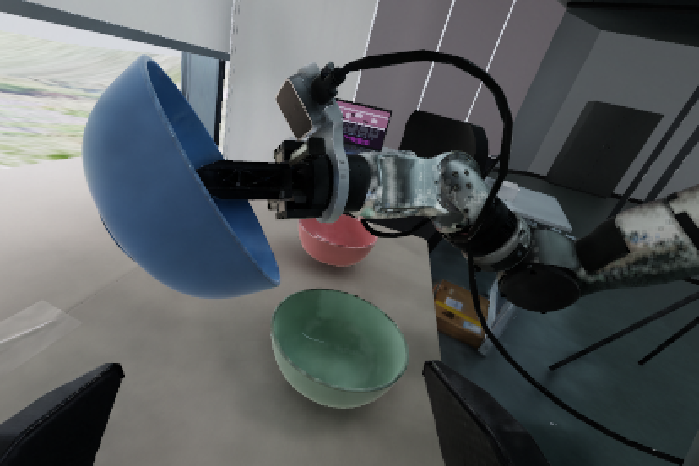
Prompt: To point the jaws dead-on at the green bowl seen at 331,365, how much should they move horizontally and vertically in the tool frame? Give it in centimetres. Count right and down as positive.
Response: [3.3, 20.3]

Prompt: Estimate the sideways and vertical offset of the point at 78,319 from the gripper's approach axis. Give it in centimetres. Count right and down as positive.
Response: [-22.7, 15.4]

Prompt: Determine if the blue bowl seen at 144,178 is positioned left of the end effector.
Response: Yes

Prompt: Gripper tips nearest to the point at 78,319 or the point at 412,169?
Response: point at 412,169

